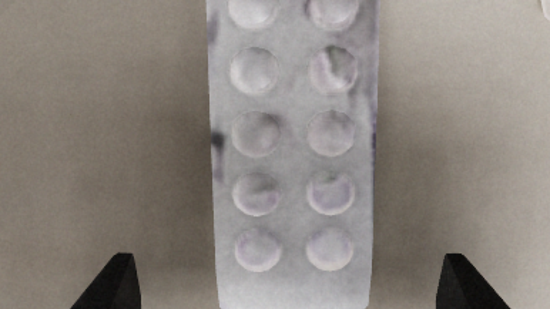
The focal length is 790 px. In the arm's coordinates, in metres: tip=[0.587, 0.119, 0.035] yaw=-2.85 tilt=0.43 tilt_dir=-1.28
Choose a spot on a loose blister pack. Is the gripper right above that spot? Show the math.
Loose blister pack: at (265, 103)
Going straight down, the gripper lands at: (286, 216)
Gap right in the picture ≈ -0.005 m
Gap up in the picture ≈ 0.025 m
Picture right, in the arm's axes = (cos(yaw), sin(yaw)) = (cos(-2.85), sin(-2.85)) = (-0.958, -0.287)
Picture up, in the arm's axes = (-sin(yaw), cos(yaw)) = (0.287, -0.958)
Move = gap right × picture right + gap up × picture up = -0.005 × (-0.958, -0.287) + 0.025 × (0.287, -0.958) = (0.012, -0.023) m
Target = tip + move = (0.587, 0.119) + (0.012, -0.023) = (0.599, 0.096) m
Distance to move = √(0.012² + (-0.023)²) = 0.026 m
Lined up (within 0.02 m)? 0.026 ≥ 0.02, so no
